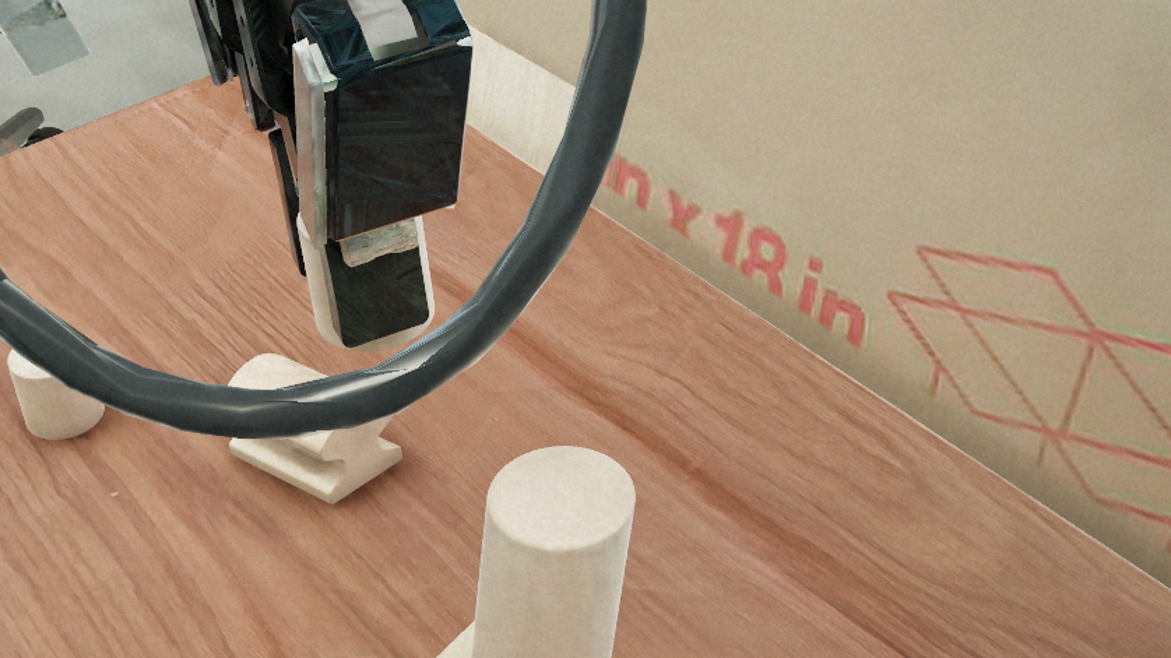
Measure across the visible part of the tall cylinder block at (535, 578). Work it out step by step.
Actual span ≈ 3.0 cm
Edges: (479, 573), (621, 587)
Apparent span = sqrt((621 - 479)^2 + (587 - 573)^2) = 143 px
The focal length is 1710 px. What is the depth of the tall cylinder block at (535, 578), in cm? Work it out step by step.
Distance from the camera = focal length * actual span / apparent span = 1710 * 3.0 / 143 = 35.9 cm
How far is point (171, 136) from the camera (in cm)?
78.2
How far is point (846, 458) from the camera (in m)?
0.573
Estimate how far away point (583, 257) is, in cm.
67.9
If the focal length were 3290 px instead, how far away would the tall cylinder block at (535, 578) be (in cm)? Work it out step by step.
Distance from the camera = focal length * actual span / apparent span = 3290 * 3.0 / 143 = 69.0 cm
